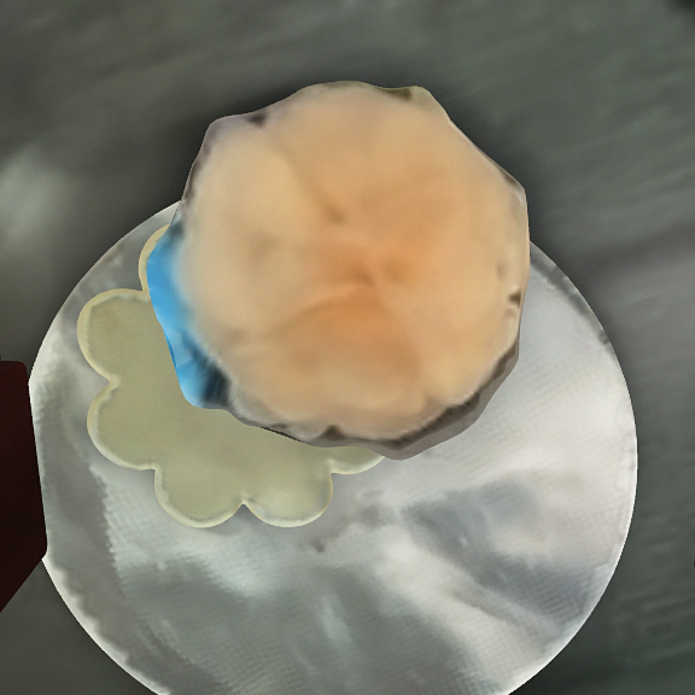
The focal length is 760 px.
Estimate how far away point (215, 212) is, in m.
0.095
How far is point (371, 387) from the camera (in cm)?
10.3
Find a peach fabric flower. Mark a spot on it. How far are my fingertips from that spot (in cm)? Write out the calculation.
Where the fingertips would meet: pixel (369, 467), depth ~ 7.6 cm
Peach fabric flower: pixel (369, 252), depth ~ 9.9 cm
Ahead = object depth - fingertip depth = 9.9 - 7.6 = 2.3 cm
Right of the fingertips ~ 0.0 cm
Down from the fingertips ~ -2.5 cm
Straight-line distance = sqrt(ahead**2 + right**2 + down**2) = sqrt(2.3**2 + 0.0**2 + (-2.5)**2) = 3.4 cm
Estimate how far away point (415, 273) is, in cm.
10.1
